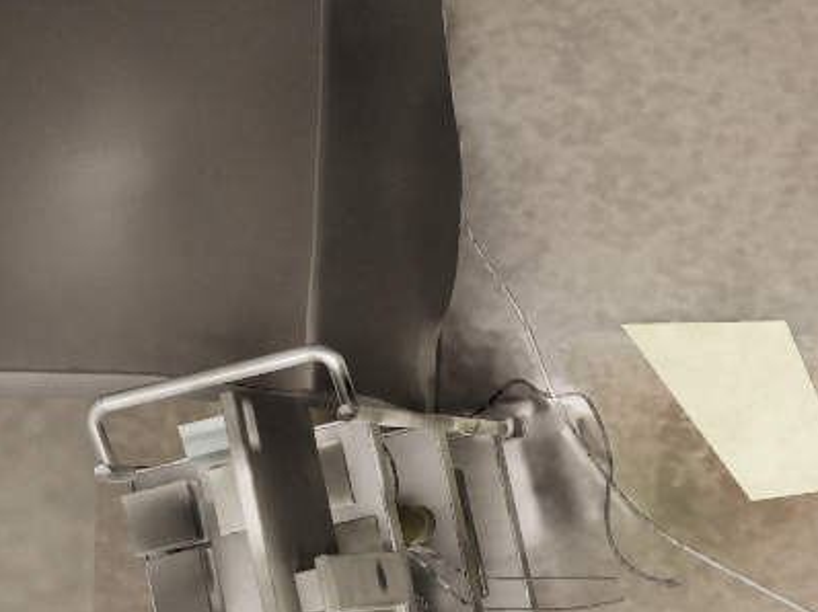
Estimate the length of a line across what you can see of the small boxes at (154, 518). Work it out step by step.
Actual span ~ 11.1 cm
Edges: (127, 524), (205, 509)
Span in pixels = sqrt((205 - 127)**2 + (524 - 509)**2) = 79 px
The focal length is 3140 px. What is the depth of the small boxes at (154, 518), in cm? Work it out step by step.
Depth = focal length * actual span / span in pixels = 3140 * 11.1 / 79 = 441.2 cm
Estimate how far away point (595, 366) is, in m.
5.44
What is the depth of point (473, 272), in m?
5.49
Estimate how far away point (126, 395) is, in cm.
443.2
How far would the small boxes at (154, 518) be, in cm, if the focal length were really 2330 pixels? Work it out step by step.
Depth = focal length * actual span / span in pixels = 2330 * 11.1 / 79 = 327.4 cm
